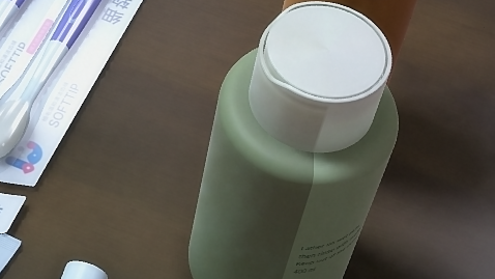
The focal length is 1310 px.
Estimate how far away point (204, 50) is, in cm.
68.4
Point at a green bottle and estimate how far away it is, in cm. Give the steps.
Pixel: (263, 276)
Opposite edges: (204, 172), (365, 219)
Apparent span = √((365 - 204)² + (219 - 172)²) = 168 px
Real span ≈ 6.8 cm
Depth = focal length · real span / apparent span = 1310 · 6.8 / 168 = 53.0 cm
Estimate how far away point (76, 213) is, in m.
0.619
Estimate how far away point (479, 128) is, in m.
0.665
